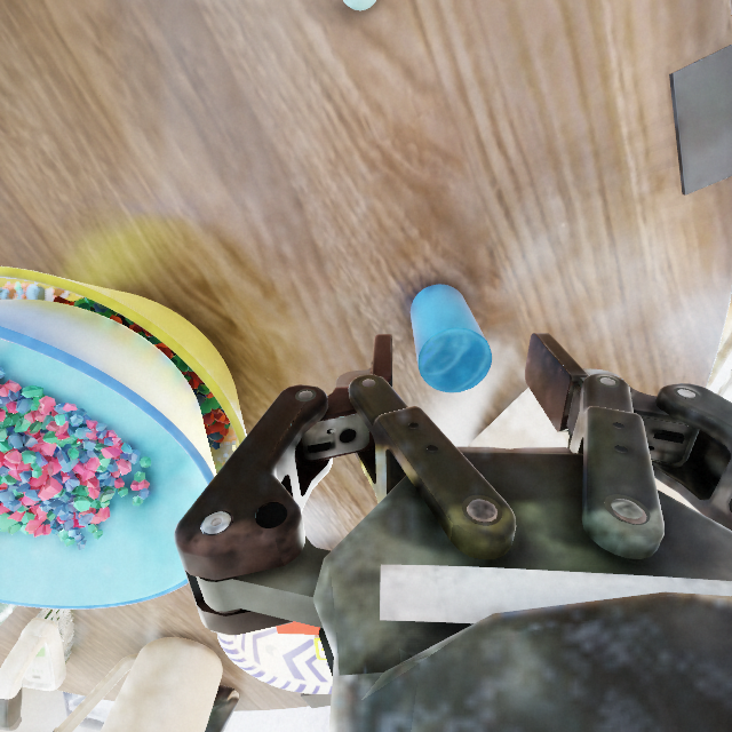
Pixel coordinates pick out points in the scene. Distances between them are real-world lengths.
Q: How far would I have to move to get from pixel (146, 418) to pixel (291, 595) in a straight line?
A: Roughly 183 mm.
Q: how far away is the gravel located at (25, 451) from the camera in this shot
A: Somewhere near 209 mm.
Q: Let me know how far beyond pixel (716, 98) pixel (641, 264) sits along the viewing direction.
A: Close to 34 mm.
